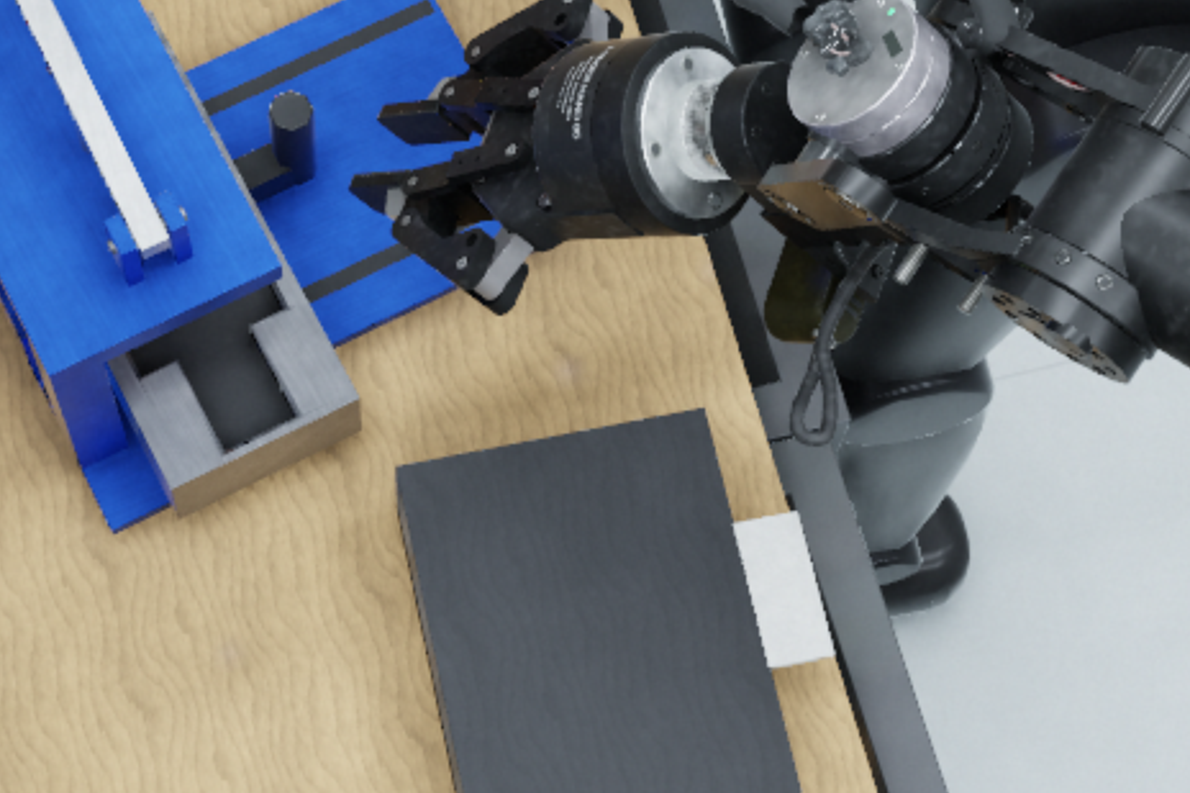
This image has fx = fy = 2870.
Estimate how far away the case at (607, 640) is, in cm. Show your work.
True size ≈ 15.7 cm
Edges: (431, 676), (820, 597)
Apparent size = √((820 - 431)² + (676 - 597)²) = 397 px
Depth = focal length · true size / apparent size = 2870 · 15.7 / 397 = 113.5 cm
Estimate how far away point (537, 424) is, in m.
1.224
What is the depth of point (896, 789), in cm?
118.4
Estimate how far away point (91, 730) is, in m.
1.175
